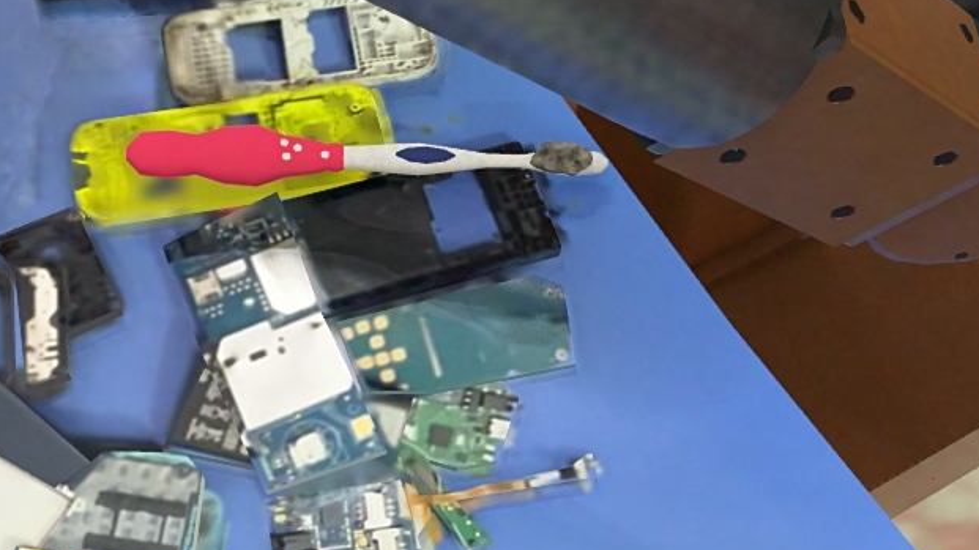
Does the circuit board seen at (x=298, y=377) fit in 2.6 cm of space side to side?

no

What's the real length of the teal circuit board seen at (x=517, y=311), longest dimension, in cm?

8.2 cm

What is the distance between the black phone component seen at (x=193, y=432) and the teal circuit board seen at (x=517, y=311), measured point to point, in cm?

12.4 cm

